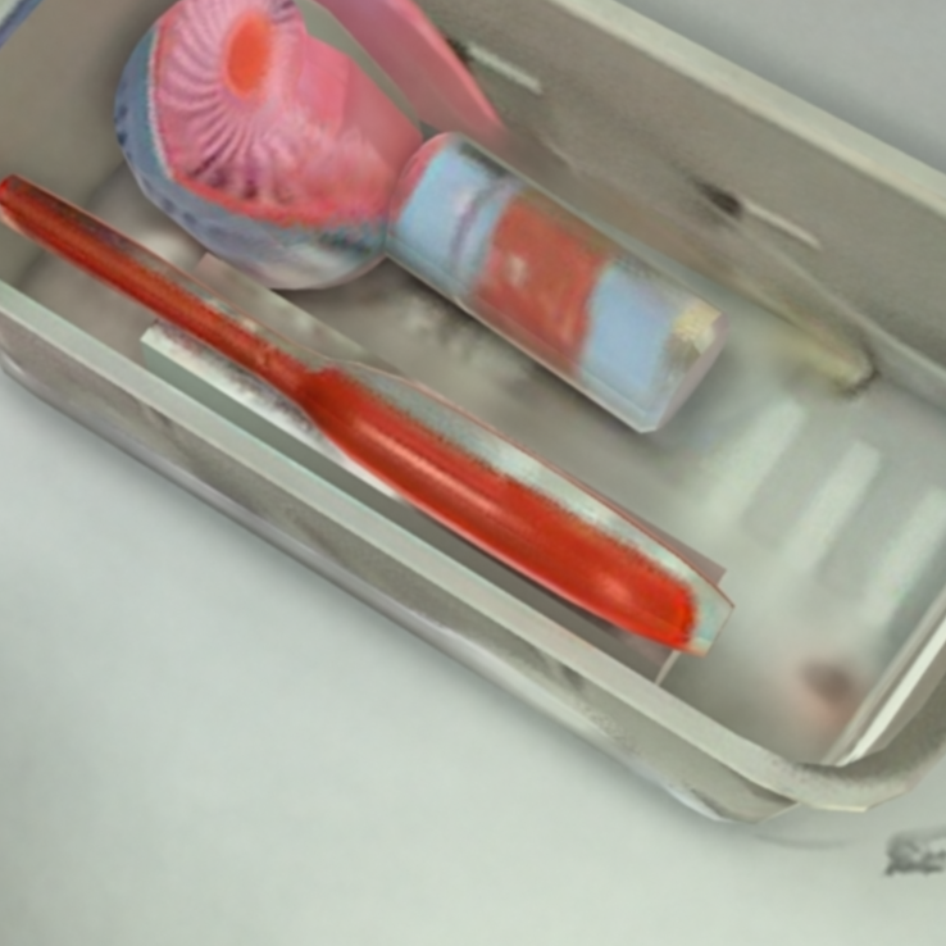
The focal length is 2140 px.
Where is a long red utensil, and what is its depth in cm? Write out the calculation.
Pixel: (463, 451)
Edge pixels: (3, 180), (719, 635)
Size in the image = √((719 - 3)² + (635 - 180)²) = 848 px
Physical size ≈ 18.7 cm
Depth = focal length × physical size / size in the image = 2140 × 18.7 / 848 = 47.2 cm
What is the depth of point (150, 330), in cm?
47.9
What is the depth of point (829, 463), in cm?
50.3
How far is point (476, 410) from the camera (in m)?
0.514
